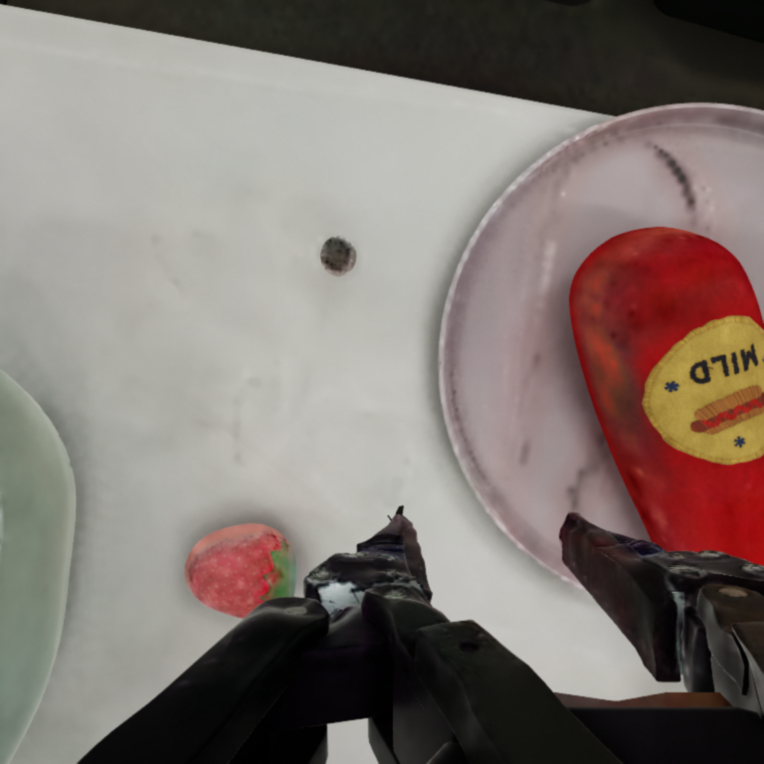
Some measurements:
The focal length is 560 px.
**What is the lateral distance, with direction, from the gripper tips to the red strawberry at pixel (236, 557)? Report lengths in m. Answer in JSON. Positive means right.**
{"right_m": -0.112}

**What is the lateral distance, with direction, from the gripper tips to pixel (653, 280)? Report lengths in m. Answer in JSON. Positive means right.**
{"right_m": 0.078}

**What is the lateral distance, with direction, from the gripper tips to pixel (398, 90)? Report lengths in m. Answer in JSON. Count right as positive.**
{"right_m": -0.030}

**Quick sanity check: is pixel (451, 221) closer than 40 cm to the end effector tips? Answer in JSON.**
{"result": true}

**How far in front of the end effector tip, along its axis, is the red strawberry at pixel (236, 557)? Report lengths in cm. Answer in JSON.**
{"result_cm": 8.9}

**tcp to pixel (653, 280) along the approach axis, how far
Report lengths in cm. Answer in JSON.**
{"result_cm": 5.1}

